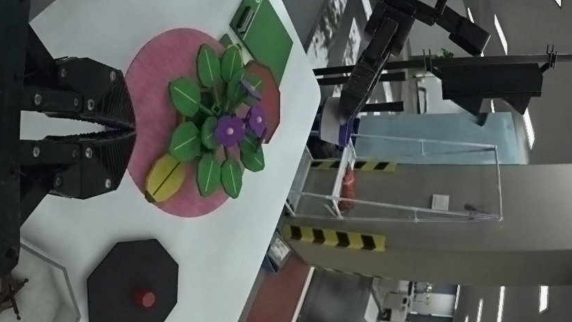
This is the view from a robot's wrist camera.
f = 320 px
How should I move, left or right, to get my gripper in line with the lid at (134,291)?
Answer:
Left
I need the approach-axis distance from the fingertips to the lid at (134,291).
Answer:
~163 mm
Left or right: where is the potted plant at (196,115) relative to the jaws?
Answer:
Right
For the tool to point directly at the potted plant at (196,115), does it move up or down in the camera picture?
Answer:
Up
What is the depth gap between the gripper fingertips and the potted plant at (196,115), along the approach direction only?
Answer:
~112 mm
In which lateral direction, left or right, does the spot at pixel (423,19) sit relative to the gripper?
Answer:
Right
